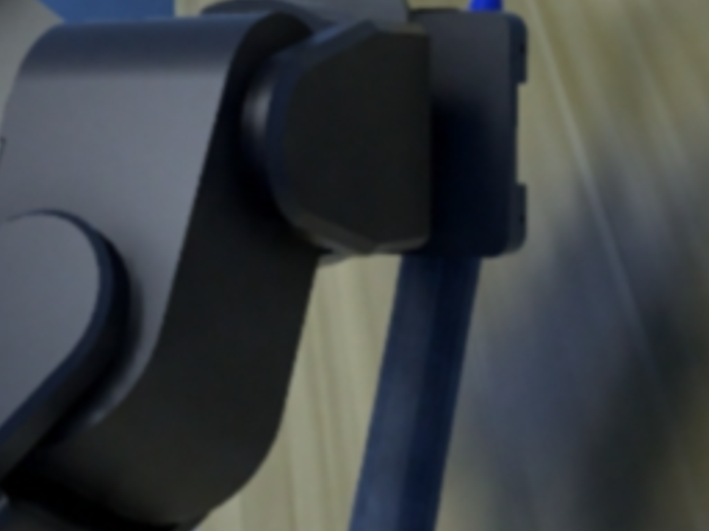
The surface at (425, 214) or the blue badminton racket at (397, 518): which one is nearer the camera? The surface at (425, 214)
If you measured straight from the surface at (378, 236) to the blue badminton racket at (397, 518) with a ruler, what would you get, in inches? About 4.9 in
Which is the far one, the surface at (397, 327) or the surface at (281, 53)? The surface at (397, 327)
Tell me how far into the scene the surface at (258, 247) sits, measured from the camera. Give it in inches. About 14.6 in
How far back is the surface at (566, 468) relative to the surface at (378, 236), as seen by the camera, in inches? About 5.9 in
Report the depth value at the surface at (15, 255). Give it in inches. About 13.5 in
